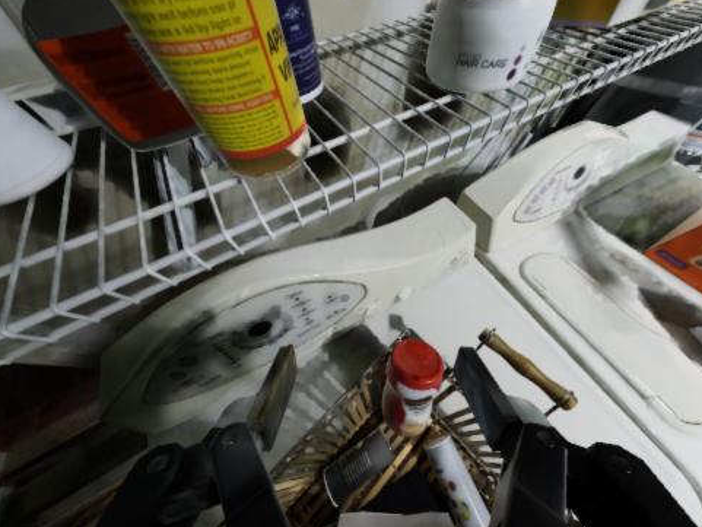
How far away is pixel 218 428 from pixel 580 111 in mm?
1729

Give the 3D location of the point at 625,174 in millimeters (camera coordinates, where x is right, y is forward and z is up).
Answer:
(690, 508, 222)

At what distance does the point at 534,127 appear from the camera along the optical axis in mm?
770

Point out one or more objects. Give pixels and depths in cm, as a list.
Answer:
- red-lidded container (397, 403): 27.0 cm
- white jar (473, 28): 17.6 cm
- white cylinder (467, 504): 25.3 cm
- yellow-labeled bottle (251, 127): 13.3 cm

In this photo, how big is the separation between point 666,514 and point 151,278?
0.73 m

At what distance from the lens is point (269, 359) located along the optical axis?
1.220 feet

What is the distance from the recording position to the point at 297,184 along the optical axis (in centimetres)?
53.8

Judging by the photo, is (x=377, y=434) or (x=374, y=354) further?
(x=374, y=354)

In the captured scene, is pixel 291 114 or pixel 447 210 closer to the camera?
pixel 291 114

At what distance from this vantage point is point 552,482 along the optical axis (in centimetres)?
5.8

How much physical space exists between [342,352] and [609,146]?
0.70 m

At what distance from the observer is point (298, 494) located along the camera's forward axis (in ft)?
0.97

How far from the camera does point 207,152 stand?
39.6 cm

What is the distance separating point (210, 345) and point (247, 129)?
0.30m

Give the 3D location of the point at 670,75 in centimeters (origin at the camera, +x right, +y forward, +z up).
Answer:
(92.7, 58.0, 54.2)

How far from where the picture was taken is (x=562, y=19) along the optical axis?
26.8 centimetres

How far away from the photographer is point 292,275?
12.45 inches

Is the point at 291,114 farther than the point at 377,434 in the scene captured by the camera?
No
